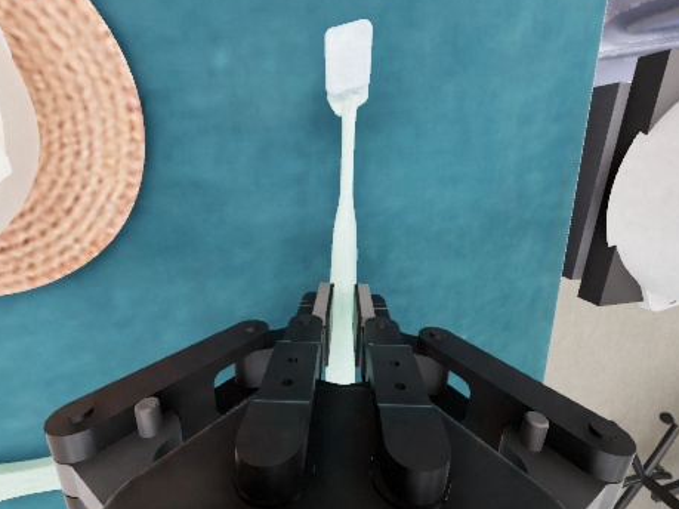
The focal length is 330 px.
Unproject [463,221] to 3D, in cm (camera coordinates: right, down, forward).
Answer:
(8.2, -2.2, 21.9)

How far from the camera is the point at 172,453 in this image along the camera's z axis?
0.215ft

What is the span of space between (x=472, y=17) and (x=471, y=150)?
0.070 meters

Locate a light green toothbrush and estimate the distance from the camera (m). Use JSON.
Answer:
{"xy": [348, 76], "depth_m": 0.126}

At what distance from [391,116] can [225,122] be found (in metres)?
0.089

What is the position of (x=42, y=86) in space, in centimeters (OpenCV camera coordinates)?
(-12.6, -7.1, 14.6)

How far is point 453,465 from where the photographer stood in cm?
6.4

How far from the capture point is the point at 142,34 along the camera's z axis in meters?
0.154

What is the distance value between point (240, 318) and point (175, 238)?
59mm

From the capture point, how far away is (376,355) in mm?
89

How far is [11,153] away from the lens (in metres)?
0.101

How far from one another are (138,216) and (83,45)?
75mm

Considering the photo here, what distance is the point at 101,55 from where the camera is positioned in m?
0.147

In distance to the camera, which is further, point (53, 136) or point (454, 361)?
point (53, 136)

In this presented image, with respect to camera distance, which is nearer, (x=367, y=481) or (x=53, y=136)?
(x=367, y=481)

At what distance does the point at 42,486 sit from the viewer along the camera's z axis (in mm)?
191

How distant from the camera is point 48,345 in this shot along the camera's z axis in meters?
0.180

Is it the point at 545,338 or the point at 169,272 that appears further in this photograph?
the point at 545,338
